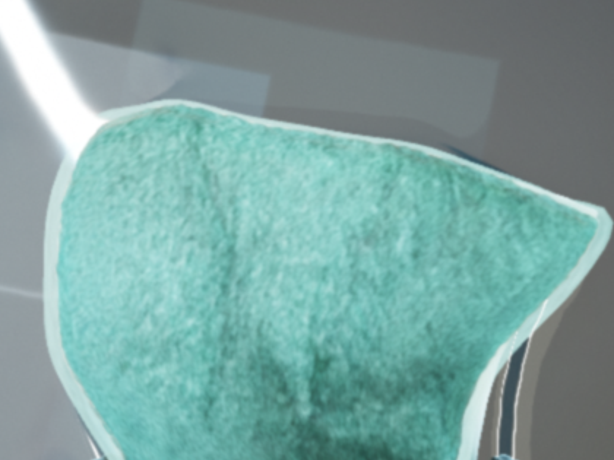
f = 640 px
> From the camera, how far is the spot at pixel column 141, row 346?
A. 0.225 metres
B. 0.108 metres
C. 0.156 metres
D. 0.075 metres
D.
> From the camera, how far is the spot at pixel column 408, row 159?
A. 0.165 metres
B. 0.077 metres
B.
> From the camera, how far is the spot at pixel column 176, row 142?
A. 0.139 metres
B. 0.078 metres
B.
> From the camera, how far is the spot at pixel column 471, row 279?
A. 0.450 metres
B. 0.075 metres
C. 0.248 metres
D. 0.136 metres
B.
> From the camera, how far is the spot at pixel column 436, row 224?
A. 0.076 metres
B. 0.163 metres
A.
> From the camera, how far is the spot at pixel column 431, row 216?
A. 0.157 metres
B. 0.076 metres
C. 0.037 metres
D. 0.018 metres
B.
